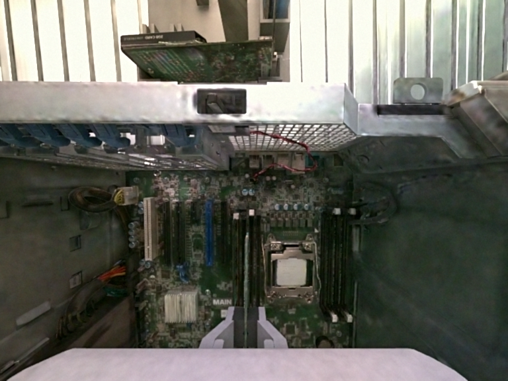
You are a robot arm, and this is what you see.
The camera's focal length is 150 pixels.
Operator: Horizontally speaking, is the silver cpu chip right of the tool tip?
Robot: Yes.
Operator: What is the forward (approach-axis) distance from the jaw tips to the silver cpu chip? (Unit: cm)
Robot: 8.3cm.
